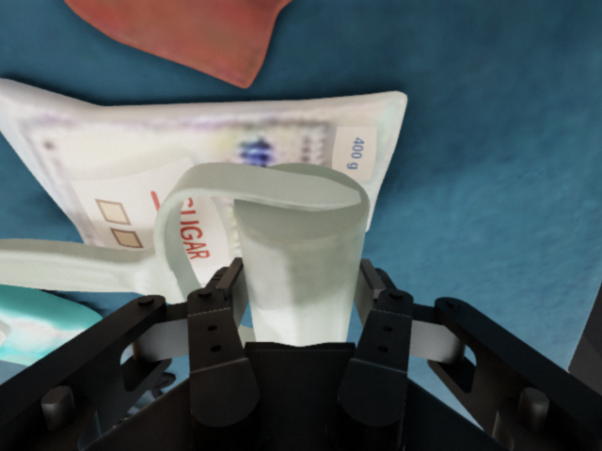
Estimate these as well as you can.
From where the picture was taken, the light green lint roller at (285, 215) is about 10.3 cm away.
The range from the camera to the point at (475, 441) is 5.5 cm.
The segment joining the point at (337, 193) and the light green lint roller at (285, 215) has a length of 2.3 cm.
